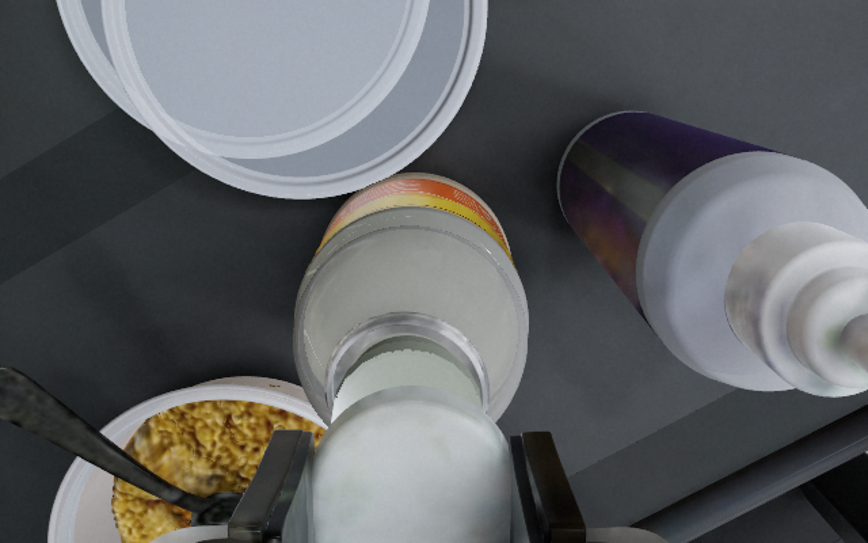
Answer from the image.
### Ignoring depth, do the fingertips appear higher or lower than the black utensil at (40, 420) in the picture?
lower

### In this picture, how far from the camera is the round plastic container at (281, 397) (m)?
approx. 0.302 m

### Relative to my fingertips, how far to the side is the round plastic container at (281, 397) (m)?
0.044 m to the left

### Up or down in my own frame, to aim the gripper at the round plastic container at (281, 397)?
down

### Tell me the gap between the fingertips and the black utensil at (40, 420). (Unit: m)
approx. 0.166 m

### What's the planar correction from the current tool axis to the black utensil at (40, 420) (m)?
0.112 m to the left and 0.034 m down

